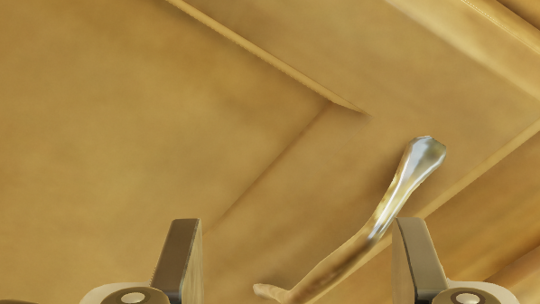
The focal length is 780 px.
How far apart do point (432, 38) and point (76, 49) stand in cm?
12.3

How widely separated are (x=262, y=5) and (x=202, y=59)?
1.57 inches

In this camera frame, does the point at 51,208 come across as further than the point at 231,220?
Yes

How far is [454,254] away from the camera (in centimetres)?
32.4

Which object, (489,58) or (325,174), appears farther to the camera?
(325,174)

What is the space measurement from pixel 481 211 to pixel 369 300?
8.1 centimetres

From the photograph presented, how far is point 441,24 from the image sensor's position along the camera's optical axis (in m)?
0.224

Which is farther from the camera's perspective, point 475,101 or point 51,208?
point 51,208

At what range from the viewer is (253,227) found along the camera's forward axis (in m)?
0.306

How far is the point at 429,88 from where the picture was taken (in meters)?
0.238

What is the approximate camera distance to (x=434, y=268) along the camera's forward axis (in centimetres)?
14.8

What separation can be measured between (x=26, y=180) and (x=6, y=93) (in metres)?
0.048

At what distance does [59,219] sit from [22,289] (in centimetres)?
7.0

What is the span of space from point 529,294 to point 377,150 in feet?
0.315

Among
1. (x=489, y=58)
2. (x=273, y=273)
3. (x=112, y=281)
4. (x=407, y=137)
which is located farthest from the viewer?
(x=112, y=281)

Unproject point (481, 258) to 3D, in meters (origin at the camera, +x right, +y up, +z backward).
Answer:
(0.088, -0.044, -0.322)

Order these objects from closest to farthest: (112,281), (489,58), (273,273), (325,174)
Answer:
(489,58) < (325,174) < (273,273) < (112,281)

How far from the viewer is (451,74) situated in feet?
0.764

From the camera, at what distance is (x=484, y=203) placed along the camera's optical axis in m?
0.299

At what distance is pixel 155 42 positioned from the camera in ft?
0.860

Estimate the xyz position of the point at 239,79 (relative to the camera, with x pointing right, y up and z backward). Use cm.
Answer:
(-1.0, 2.5, -26.5)

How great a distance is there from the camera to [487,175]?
11.36 inches

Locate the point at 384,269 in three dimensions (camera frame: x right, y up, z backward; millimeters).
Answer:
(50, -51, -340)
